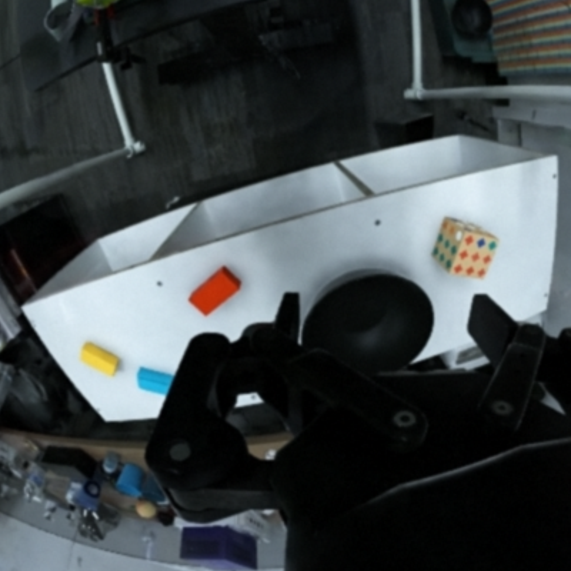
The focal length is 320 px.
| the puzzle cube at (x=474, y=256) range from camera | 34.4 centimetres |
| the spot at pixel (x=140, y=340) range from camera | 47.3 centimetres |
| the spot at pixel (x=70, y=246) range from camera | 117.3 centimetres |
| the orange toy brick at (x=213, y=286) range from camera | 39.8 centimetres |
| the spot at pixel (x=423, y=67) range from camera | 94.1 centimetres |
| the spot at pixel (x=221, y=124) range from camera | 106.8 centimetres |
